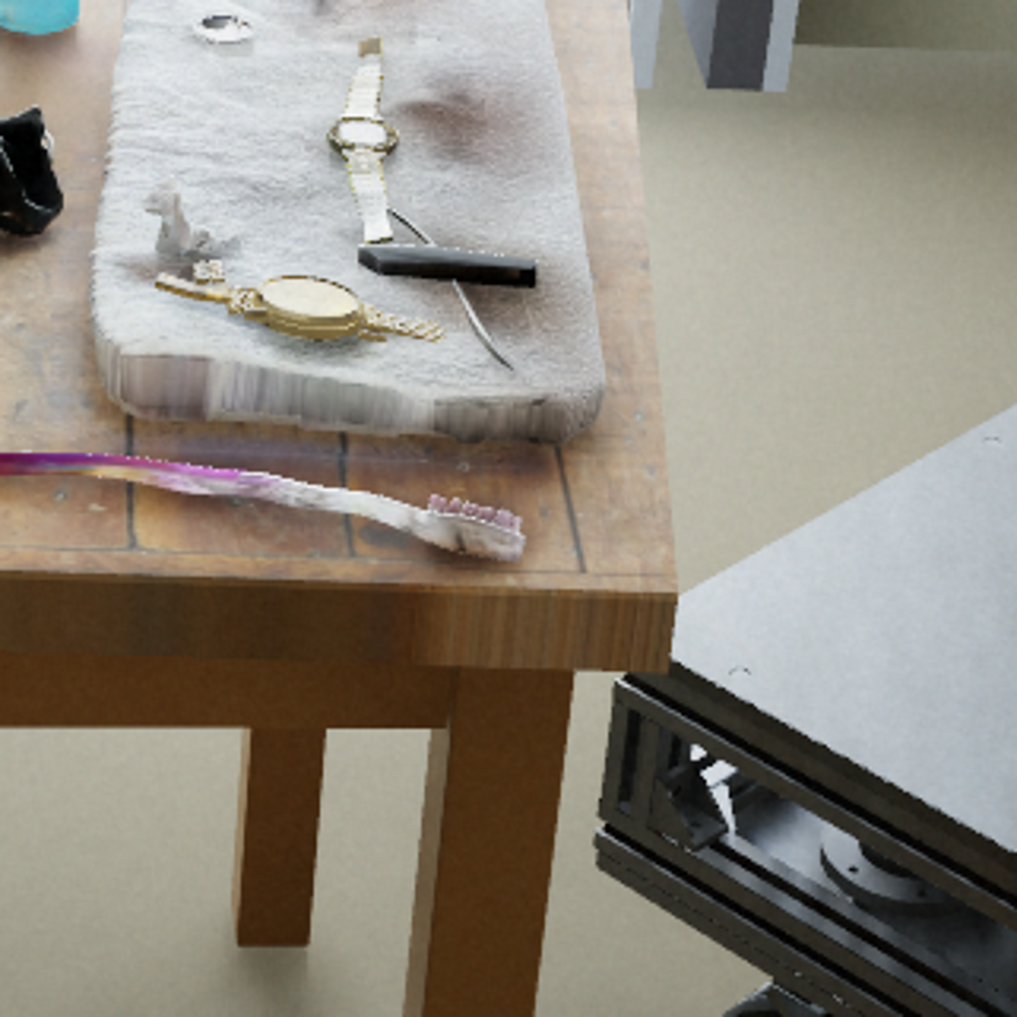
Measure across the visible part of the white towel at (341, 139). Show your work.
True size ≈ 19.0 cm
Opposite edges: (111, 123), (572, 157)
Size in pixels = √((572 - 111)² + (157 - 123)²) = 462 px
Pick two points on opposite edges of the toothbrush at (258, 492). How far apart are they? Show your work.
True size ≈ 17.8 cm
Opposite edges: (23, 453), (522, 536)
Size in pixels = √((522 - 23)² + (536 - 453)²) = 506 px
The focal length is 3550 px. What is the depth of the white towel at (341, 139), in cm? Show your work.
Distance = focal length × true size / size in pixels = 3550 × 19.0 / 462 = 146.0 cm
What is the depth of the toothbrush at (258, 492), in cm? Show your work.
Distance = focal length × true size / size in pixels = 3550 × 17.8 / 506 = 124.9 cm
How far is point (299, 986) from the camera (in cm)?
209.1
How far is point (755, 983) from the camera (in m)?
2.107
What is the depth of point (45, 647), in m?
1.222
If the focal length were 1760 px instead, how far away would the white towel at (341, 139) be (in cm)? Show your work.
Distance = focal length × true size / size in pixels = 1760 × 19.0 / 462 = 72.4 cm
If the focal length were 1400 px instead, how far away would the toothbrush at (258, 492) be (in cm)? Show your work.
Distance = focal length × true size / size in pixels = 1400 × 17.8 / 506 = 49.2 cm
